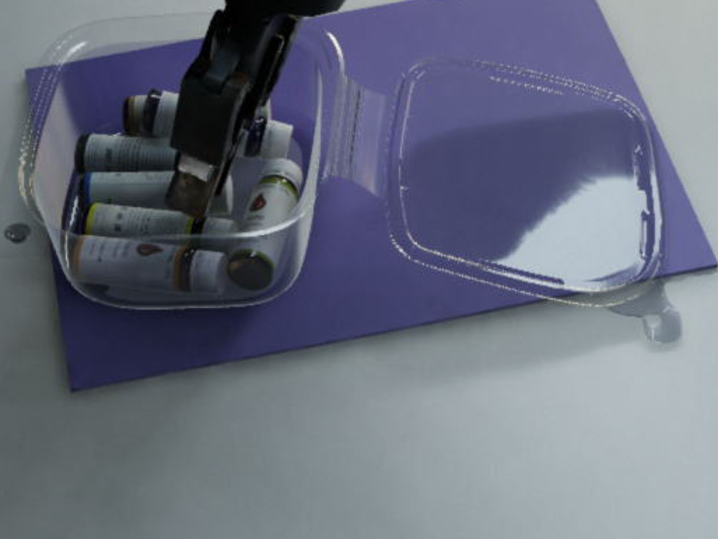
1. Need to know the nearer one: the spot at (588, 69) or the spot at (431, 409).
The spot at (431, 409)
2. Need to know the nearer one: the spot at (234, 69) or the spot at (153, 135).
The spot at (234, 69)
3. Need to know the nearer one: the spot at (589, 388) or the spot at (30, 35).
The spot at (589, 388)
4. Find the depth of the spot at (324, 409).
107 cm
